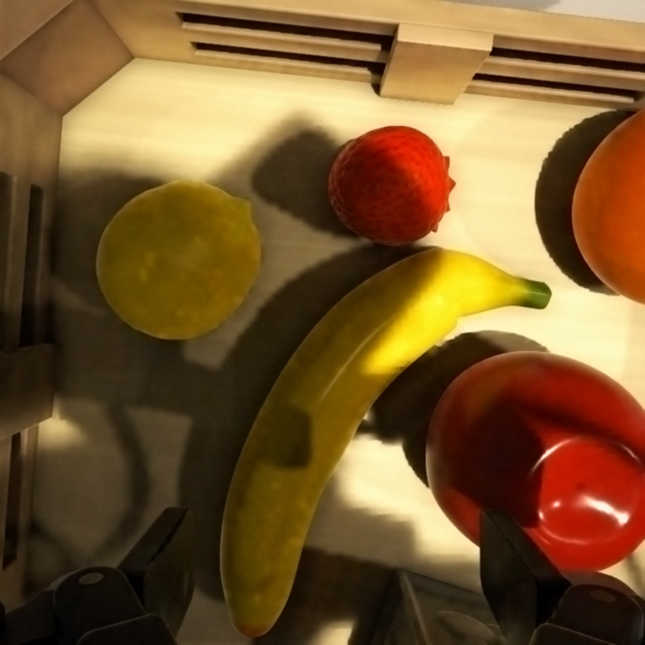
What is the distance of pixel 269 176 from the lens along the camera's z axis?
219 mm

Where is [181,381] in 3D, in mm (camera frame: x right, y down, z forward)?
(-59, 25, 223)

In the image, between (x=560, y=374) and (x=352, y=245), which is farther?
(x=352, y=245)

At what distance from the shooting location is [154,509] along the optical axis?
22.5 centimetres

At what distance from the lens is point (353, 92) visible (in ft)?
0.714

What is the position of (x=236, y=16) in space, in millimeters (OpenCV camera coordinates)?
(-28, -101, 175)

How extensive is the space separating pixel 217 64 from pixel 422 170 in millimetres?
98

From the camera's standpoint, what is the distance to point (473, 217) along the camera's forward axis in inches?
8.69

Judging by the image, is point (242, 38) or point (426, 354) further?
point (426, 354)

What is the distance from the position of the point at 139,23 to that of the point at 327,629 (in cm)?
25.0

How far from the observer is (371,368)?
0.619 ft

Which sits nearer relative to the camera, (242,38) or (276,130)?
(242,38)

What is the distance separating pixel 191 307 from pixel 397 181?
81 mm

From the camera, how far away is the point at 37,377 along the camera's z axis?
207mm

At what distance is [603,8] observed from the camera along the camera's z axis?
223mm

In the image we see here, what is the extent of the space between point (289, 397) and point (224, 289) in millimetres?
45

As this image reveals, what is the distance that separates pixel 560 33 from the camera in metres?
0.170

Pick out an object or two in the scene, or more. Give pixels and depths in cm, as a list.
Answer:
- strawberry (370, 183): 17.5 cm
- yellow banana (399, 330): 18.8 cm
- yellow fruit (158, 285): 16.9 cm
